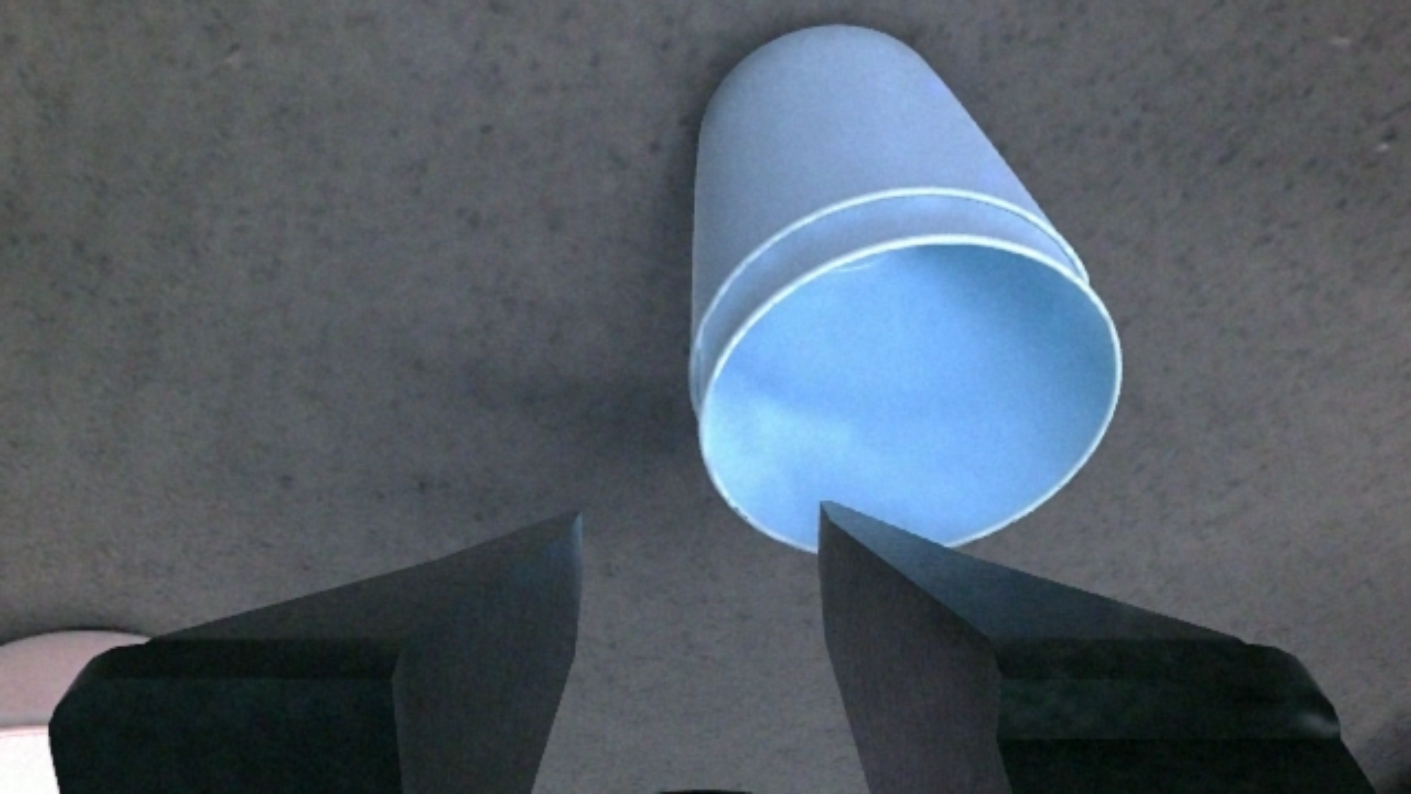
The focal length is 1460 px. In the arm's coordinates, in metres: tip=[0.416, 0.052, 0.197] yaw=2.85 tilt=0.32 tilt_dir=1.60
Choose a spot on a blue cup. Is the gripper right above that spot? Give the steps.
Blue cup: at (779, 115)
Where the gripper would land: (626, 7)
Gap right in the picture ≈ 0.028 m
Gap up in the picture ≈ -0.005 m
Picture right, in the arm's axes = (cos(yaw), sin(yaw)) = (cos(2.85), sin(2.85)) = (-0.958, 0.287)
Picture up, in the arm's axes = (-sin(yaw), cos(yaw)) = (-0.287, -0.958)
Move = gap right × picture right + gap up × picture up = 0.028 × (-0.958, 0.287) + (-0.005) × (-0.287, -0.958) = (-0.025, 0.013) m
Goal = tip + move = (0.416, 0.052) + (-0.025, 0.013) = (0.391, 0.065) m
Distance to move = √((-0.025)² + 0.013²) = 0.028 m
Lined up (within 0.02 m)? 0.028 ≥ 0.02, so no
